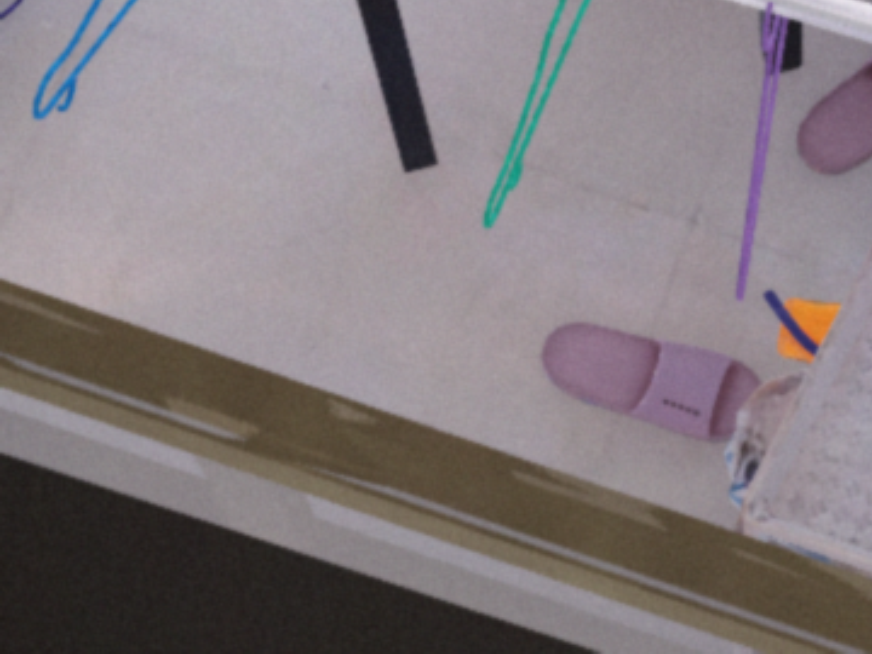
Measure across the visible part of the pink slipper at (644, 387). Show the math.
Physical span ~ 10.0 cm
Edges: (634, 418), (661, 339)
Apparent span = sqrt((661 - 634)**2 + (418 - 339)**2) = 83 px
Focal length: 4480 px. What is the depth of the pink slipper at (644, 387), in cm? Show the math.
Distance = focal length * physical span / apparent span = 4480 * 10.0 / 83 = 539.8 cm
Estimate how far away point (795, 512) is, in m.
4.299
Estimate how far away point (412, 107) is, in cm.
522.8
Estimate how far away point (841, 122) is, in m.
5.431
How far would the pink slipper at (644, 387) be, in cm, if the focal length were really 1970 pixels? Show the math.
Distance = focal length * physical span / apparent span = 1970 * 10.0 / 83 = 237.3 cm
